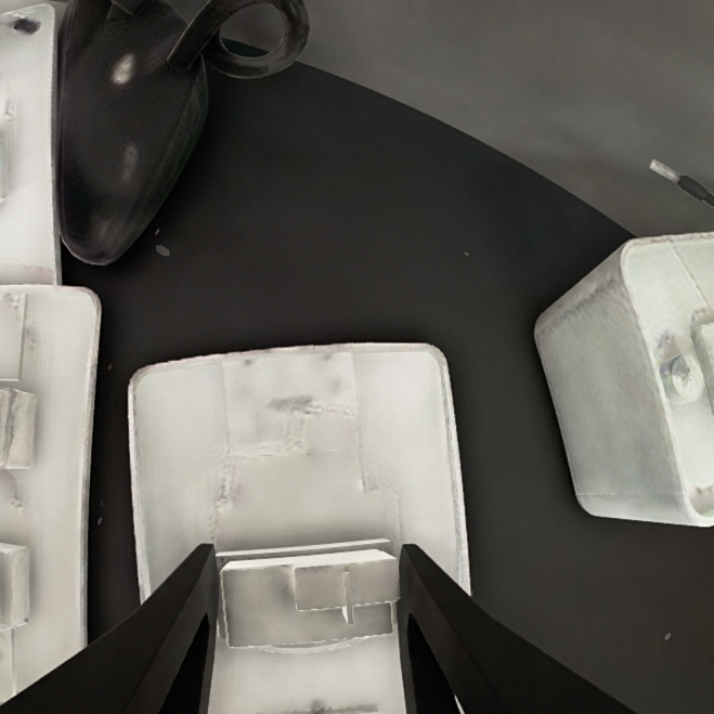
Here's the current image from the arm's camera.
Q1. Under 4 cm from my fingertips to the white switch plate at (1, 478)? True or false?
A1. False

